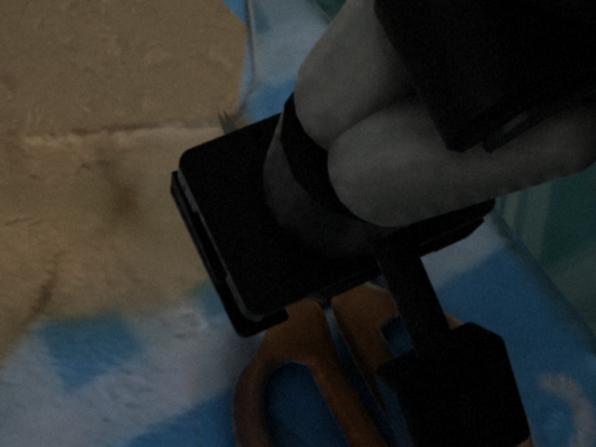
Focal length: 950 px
Quick one: depth of the point at 280,320? [cm] A rough figure will do. 36
Would the point at 454,118 be farther from the viewpoint than the point at 8,129? No.
Distance of the point at 280,320 relative to the point at 464,138? [cm] A rough figure will do. 13
Estimate the distance that separates the point at 274,304 and the point at 8,129. [cm] A rough figure will do. 22
How far away from the viewer does the point at 200,96 sit? [cm] A rough figure will do. 50
For this image, determine the depth of the point at 343,287. [cm] A rough figure will do. 34
The point at 343,287 to the point at 454,118, how far? [cm] A rough figure will do. 11
